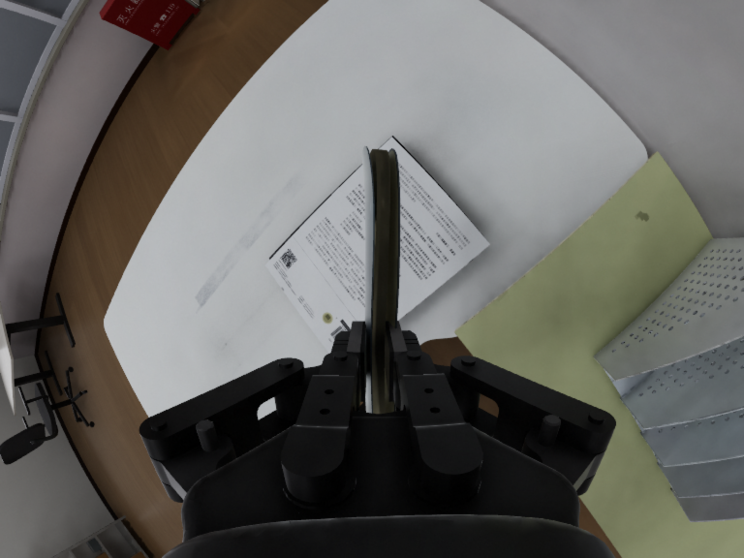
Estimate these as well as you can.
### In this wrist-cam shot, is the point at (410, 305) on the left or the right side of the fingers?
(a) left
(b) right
b

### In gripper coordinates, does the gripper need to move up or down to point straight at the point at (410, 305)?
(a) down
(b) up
a

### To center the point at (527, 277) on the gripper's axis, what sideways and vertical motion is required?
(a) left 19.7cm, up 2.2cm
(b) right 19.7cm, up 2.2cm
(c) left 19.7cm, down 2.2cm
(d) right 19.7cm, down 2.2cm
d

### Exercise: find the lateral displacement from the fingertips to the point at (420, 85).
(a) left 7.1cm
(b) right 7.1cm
b

